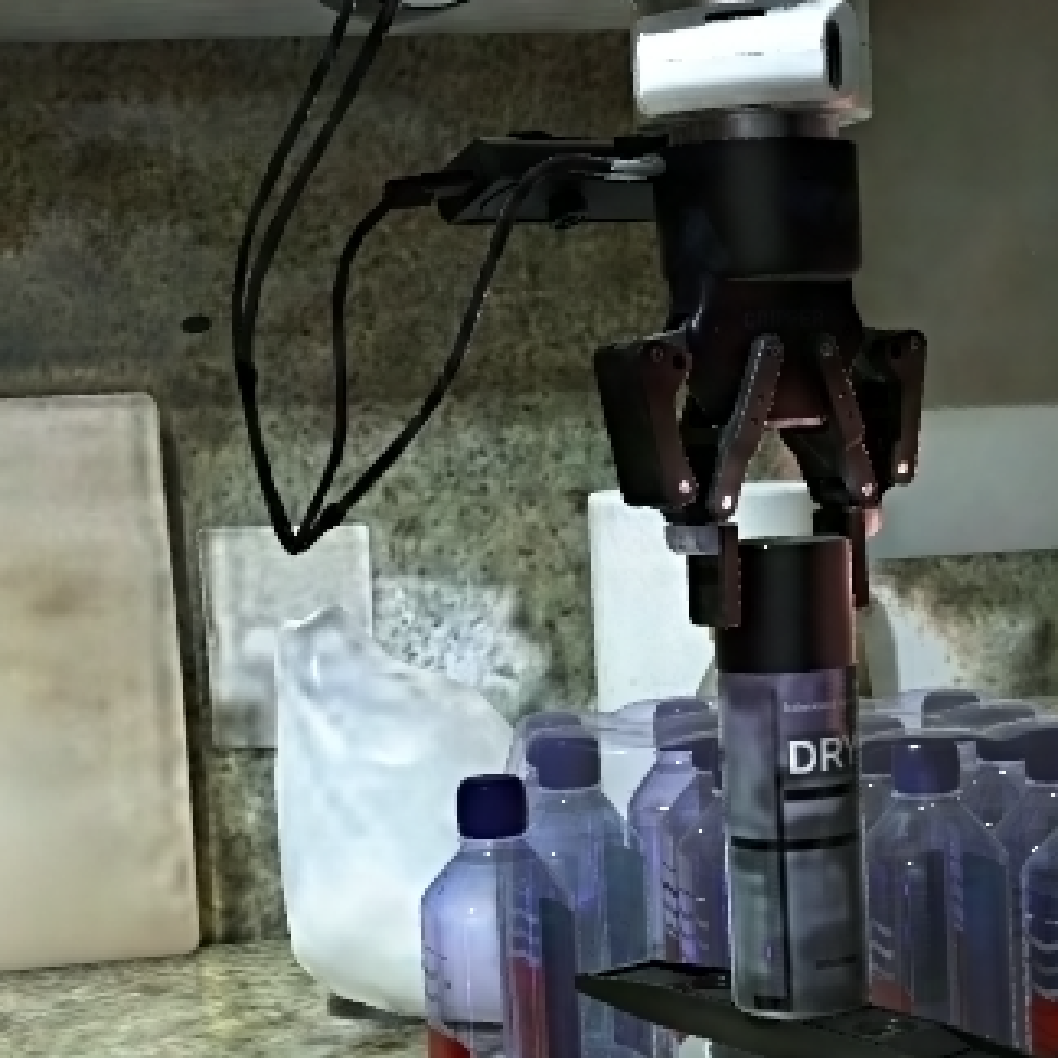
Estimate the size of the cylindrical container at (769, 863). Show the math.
True size ≈ 12.5 cm
Edges: (786, 673), (803, 1018)
Size in the image = sqrt((803 - 786)^2 + (1018 - 673)^2) = 345 px
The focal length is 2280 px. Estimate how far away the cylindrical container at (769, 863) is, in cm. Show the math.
Distance from the camera = focal length * true size / size in the image = 2280 * 12.5 / 345 = 82.6 cm
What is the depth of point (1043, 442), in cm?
162.0
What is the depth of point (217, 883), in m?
1.493
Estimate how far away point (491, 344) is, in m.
1.509
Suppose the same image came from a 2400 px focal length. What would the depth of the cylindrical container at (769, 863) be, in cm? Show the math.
Distance from the camera = focal length * true size / size in the image = 2400 * 12.5 / 345 = 87.0 cm
